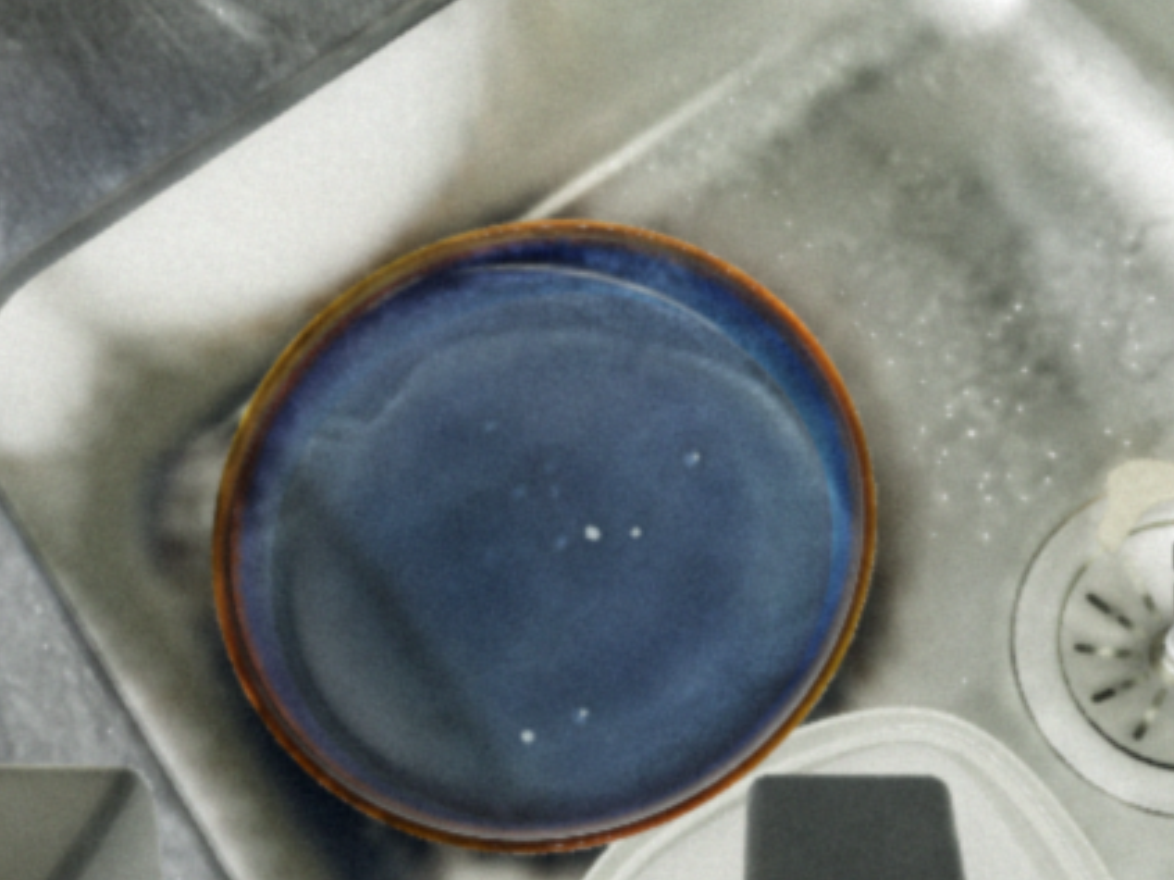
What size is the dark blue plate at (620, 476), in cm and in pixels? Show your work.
Real size ≈ 22.0 cm
Opposite edges: (211, 535), (877, 535)
Size in the image = 877 − 211 = 666 px
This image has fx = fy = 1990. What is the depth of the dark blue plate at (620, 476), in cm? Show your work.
Distance from the camera = focal length × real size ÷ size in the image = 1990 × 22.0 ÷ 666 = 65.7 cm
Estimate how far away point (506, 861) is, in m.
0.642
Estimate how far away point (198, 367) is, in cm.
66.8
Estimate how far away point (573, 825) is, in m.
0.617
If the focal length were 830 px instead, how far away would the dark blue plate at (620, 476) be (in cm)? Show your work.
Distance from the camera = focal length × real size ÷ size in the image = 830 × 22.0 ÷ 666 = 27.4 cm
